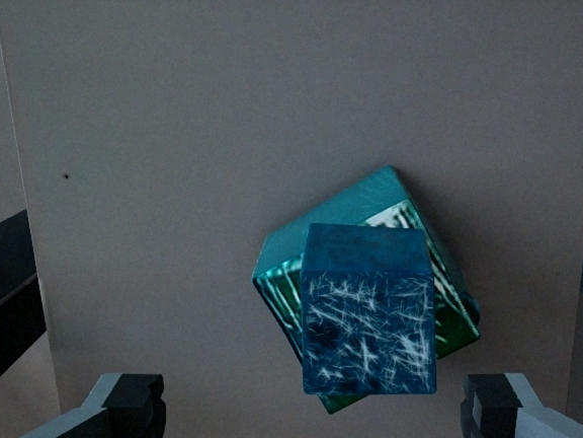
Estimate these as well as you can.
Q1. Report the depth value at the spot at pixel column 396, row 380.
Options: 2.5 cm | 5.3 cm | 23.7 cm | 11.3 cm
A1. 23.7 cm

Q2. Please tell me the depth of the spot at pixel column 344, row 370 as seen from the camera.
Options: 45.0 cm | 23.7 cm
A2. 23.7 cm

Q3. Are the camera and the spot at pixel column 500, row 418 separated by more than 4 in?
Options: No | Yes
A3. Yes

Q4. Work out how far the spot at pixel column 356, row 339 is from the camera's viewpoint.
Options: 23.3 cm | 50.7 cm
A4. 23.3 cm

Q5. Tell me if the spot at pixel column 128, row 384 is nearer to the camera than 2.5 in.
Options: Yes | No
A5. No

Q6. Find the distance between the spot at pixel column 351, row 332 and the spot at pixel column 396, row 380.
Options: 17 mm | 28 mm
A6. 28 mm

